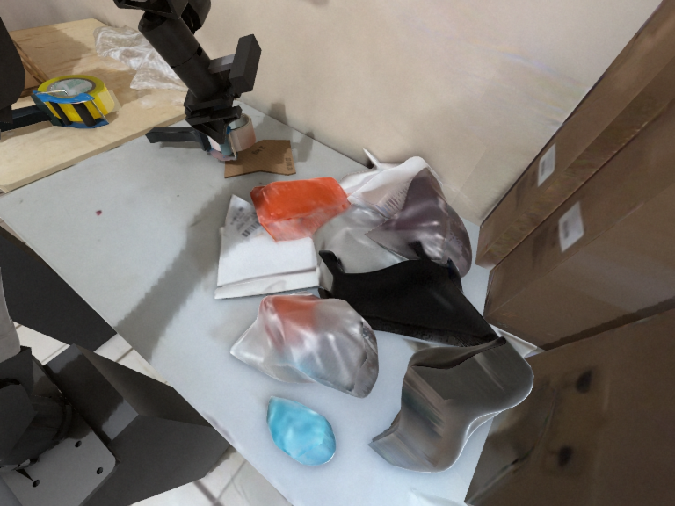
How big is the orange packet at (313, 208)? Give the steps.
Actual size ~ 17.4 cm
Opposite edges: (256, 214), (349, 205)
Apparent size = sqrt((349 - 256)**2 + (214 - 205)**2) = 93 px
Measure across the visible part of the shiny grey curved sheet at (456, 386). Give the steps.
Actual size ~ 20.0 cm
Opposite edges: (381, 456), (507, 340)
Apparent size = sqrt((507 - 381)**2 + (456 - 340)**2) = 171 px
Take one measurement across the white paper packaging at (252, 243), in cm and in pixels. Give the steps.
Actual size ~ 16.5 cm
Opposite edges: (219, 246), (312, 239)
Apparent size = sqrt((312 - 219)**2 + (246 - 239)**2) = 93 px
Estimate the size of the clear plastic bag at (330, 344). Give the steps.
Actual size ~ 18.3 cm
Opposite edges: (250, 325), (377, 356)
Apparent size = sqrt((377 - 250)**2 + (356 - 325)**2) = 131 px
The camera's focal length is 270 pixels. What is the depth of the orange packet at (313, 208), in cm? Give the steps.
Distance = focal length * actual size / apparent size = 270 * 17.4 / 93 = 50.5 cm
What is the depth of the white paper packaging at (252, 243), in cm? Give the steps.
Distance = focal length * actual size / apparent size = 270 * 16.5 / 93 = 47.9 cm
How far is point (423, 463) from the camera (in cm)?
31.0
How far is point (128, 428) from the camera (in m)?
0.32
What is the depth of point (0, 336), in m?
0.23
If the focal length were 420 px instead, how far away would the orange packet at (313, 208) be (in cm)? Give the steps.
Distance = focal length * actual size / apparent size = 420 * 17.4 / 93 = 78.6 cm
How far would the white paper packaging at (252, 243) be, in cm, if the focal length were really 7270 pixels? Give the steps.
Distance = focal length * actual size / apparent size = 7270 * 16.5 / 93 = 1289.8 cm
